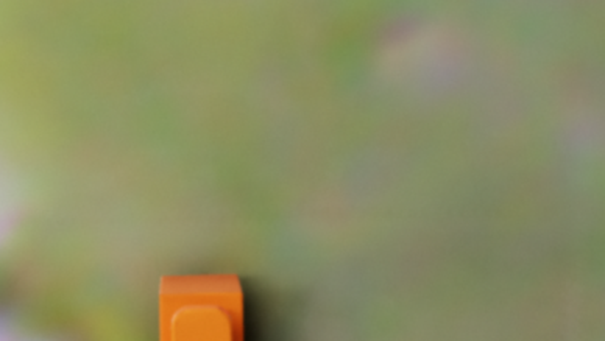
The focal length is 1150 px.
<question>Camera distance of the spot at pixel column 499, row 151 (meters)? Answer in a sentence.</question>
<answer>The spot at pixel column 499, row 151 sits about 0.119 m away.</answer>
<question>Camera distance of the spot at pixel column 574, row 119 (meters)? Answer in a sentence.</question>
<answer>The spot at pixel column 574, row 119 sits about 0.119 m away.</answer>
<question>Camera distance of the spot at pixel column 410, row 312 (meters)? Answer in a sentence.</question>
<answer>The spot at pixel column 410, row 312 sits about 0.119 m away.</answer>
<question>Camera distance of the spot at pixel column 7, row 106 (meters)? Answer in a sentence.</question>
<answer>The spot at pixel column 7, row 106 sits about 0.113 m away.</answer>
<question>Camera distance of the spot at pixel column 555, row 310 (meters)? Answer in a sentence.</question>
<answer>The spot at pixel column 555, row 310 sits about 0.121 m away.</answer>
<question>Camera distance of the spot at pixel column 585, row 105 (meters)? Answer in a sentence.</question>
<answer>The spot at pixel column 585, row 105 sits about 0.119 m away.</answer>
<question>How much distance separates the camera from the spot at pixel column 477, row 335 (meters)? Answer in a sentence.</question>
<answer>The spot at pixel column 477, row 335 sits about 0.120 m away.</answer>
